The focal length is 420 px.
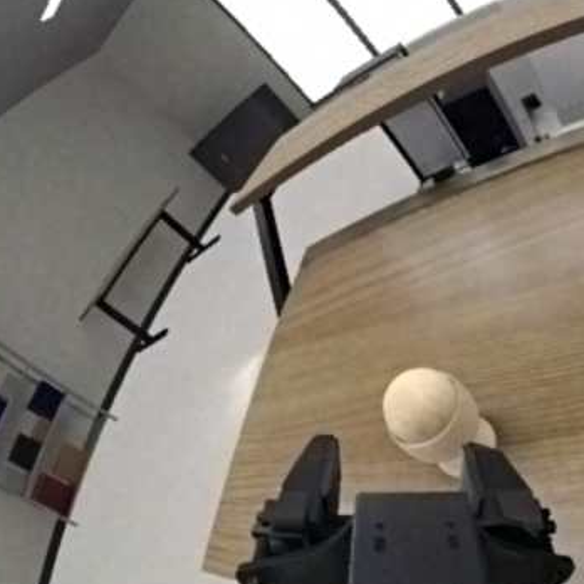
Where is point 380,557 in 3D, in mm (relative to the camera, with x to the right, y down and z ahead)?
(16, 53, 70)

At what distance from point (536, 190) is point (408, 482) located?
29.3 centimetres

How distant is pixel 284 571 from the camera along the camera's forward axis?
0.324 ft

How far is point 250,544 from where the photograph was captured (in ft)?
1.028

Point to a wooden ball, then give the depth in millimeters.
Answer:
(430, 406), 189 millimeters

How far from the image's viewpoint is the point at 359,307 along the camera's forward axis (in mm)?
421

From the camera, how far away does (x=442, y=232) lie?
1.334 ft

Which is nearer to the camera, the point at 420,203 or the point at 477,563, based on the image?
the point at 477,563

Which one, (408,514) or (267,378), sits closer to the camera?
(408,514)

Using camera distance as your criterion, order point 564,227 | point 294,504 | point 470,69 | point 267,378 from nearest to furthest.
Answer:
point 294,504, point 564,227, point 470,69, point 267,378

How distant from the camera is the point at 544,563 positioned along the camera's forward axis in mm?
83

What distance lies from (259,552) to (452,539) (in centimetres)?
6.6

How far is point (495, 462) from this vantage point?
0.422ft

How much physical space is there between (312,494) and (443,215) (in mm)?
370

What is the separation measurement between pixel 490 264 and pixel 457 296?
41 mm

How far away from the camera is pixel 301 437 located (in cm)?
35.7

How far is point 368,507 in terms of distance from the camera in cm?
8.5

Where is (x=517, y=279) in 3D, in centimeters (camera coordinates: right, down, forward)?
(17.3, -1.5, 29.2)
